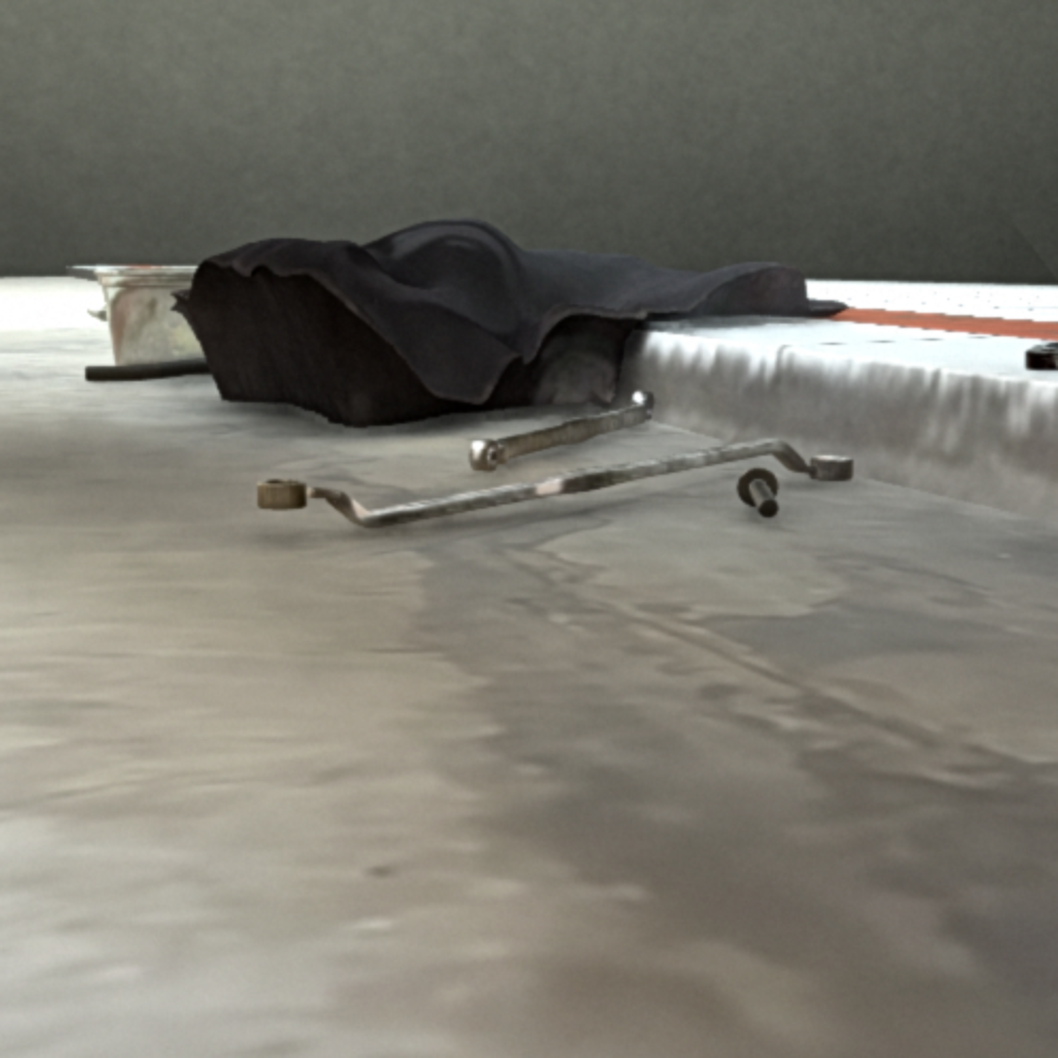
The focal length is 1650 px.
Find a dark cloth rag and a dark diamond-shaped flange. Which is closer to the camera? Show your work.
Dark cloth rag: pixel (435, 301), depth: about 70.1 cm
Dark diamond-shaped flange: pixel (1050, 356), depth: about 48.7 cm
Compare the depths: 48.7 < 70.1
Closer: dark diamond-shaped flange
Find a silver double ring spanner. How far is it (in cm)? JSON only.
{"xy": [490, 458], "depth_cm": 56.4}
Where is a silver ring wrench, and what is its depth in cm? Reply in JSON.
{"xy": [273, 490], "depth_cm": 43.3}
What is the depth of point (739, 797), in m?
0.232
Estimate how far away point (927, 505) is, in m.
0.487
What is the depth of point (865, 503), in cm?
49.2
